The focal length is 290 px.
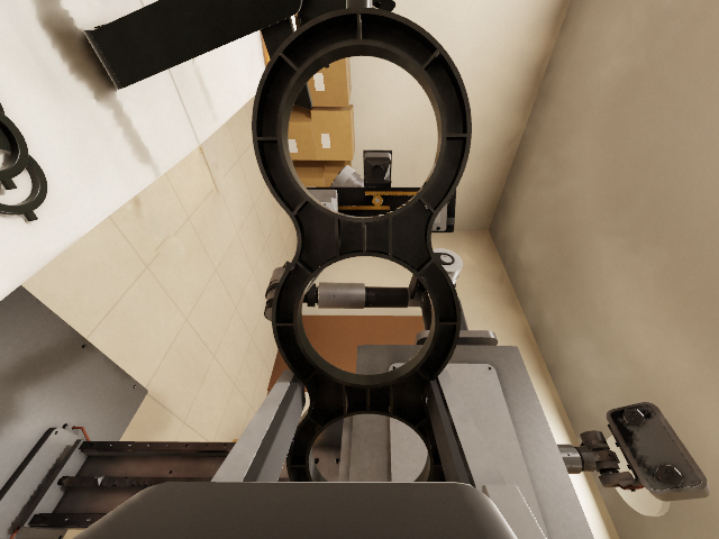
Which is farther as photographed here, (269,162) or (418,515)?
(269,162)

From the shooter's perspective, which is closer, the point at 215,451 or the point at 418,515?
the point at 418,515

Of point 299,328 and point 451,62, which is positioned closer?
point 451,62

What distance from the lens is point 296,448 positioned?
0.362 ft

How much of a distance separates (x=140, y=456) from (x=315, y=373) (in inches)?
32.16

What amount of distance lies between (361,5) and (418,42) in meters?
0.017

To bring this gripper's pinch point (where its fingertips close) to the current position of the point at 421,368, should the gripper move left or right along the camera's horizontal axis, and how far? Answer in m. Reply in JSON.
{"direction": "right", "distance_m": 0.019}

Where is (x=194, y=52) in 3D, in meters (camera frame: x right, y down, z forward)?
(-0.172, -0.231, 0.319)

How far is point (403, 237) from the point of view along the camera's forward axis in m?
0.089

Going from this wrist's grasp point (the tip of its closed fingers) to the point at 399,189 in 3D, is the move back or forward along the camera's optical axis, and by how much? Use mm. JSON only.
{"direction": "forward", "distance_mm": 174}

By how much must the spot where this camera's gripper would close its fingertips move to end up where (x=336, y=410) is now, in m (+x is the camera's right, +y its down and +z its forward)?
(-0.011, 0.009, 0.003)

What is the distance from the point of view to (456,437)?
0.239ft

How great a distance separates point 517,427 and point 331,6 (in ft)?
1.834

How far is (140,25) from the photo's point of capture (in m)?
0.306

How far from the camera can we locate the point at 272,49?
324 millimetres

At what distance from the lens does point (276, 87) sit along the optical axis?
0.270 feet

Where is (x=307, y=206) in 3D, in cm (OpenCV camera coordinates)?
(-1.5, -1.9, 8.9)

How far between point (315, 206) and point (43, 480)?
36.64 inches

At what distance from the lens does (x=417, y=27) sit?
0.073 metres

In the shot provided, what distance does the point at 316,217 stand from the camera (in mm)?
90

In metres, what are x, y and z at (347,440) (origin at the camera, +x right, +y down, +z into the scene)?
(-0.014, 0.242, 0.410)

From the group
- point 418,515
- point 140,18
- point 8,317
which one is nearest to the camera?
point 418,515

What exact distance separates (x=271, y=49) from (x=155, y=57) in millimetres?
123

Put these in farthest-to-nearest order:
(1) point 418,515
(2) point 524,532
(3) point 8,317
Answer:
(3) point 8,317, (2) point 524,532, (1) point 418,515

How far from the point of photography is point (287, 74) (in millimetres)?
81

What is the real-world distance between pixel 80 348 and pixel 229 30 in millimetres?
777

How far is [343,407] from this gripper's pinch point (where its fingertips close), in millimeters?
11
